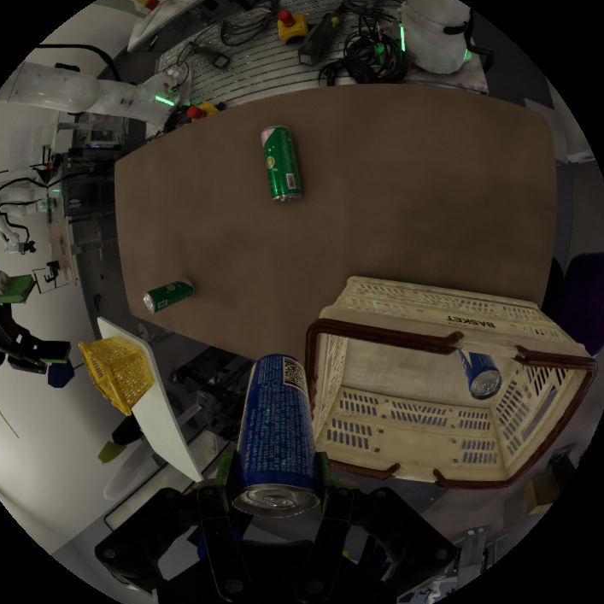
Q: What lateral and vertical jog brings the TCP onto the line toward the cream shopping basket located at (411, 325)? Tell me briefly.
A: 136 mm right and 82 mm up, roughly.
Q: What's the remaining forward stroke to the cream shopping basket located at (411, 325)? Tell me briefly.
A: 78 mm from the fingertips.
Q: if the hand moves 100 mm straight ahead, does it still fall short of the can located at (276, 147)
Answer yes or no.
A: yes
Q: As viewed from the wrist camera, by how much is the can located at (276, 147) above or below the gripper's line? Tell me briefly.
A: 360 mm up.
